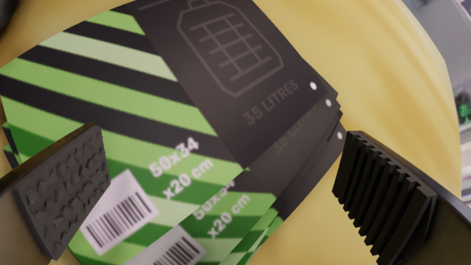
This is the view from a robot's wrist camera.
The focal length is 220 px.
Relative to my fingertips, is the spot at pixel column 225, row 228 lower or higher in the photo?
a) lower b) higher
a)
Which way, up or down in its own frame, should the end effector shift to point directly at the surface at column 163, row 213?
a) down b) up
a)
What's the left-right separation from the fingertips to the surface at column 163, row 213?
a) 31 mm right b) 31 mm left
b)
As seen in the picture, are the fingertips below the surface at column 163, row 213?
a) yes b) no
b)
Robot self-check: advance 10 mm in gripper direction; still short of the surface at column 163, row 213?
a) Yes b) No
a)
